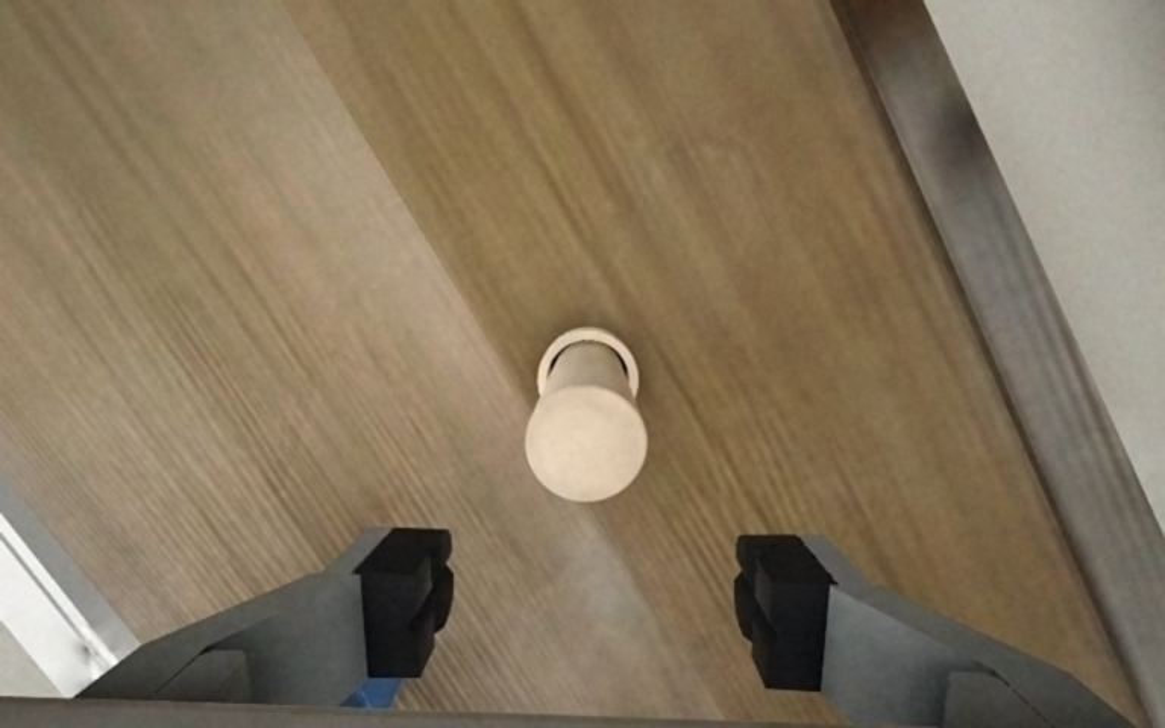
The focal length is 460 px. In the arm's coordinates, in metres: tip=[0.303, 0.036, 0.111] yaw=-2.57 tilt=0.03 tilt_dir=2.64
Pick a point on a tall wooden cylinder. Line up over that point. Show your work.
Tall wooden cylinder: at (587, 402)
Going straight down, the gripper lands at: (592, 488)
Error right in the image ≈ 0.000 m
Error up in the image ≈ 0.025 m
Image right, in the arm's axes = (cos(yaw), sin(yaw)) = (cos(-2.57), sin(-2.57)) = (-0.841, -0.541)
Image up, in the arm's axes = (-sin(yaw), cos(yaw)) = (0.541, -0.841)
Move = error right × image right + error up × image up = 0.000 × (-0.841, -0.541) + 0.025 × (0.541, -0.841) = (0.014, -0.021) m
Goal = tip + move = (0.303, 0.036) + (0.014, -0.021) = (0.317, 0.015) m
Distance to move = √(0.014² + (-0.021)²) = 0.025 m
Lined up before moving (within 0.02 m)? 0.025 ≥ 0.02, so no
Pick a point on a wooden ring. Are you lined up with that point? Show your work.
Wooden ring: at (565, 338)
Going straight down, the gripper lands at: (592, 488)
Error right in the image ≈ -0.011 m
Error up in the image ≈ 0.031 m
Image right, in the arm's axes = (cos(yaw), sin(yaw)) = (cos(-2.57), sin(-2.57)) = (-0.841, -0.541)
Image up, in the arm's axes = (-sin(yaw), cos(yaw)) = (0.541, -0.841)
Move = error right × image right + error up × image up = -0.011 × (-0.841, -0.541) + 0.031 × (0.541, -0.841) = (0.026, -0.020) m
Goal = tip + move = (0.303, 0.036) + (0.026, -0.020) = (0.329, 0.016) m
Distance to move = √(0.026² + (-0.020)²) = 0.033 m
Lined up (within 0.02 m)? 0.033 ≥ 0.02, so no
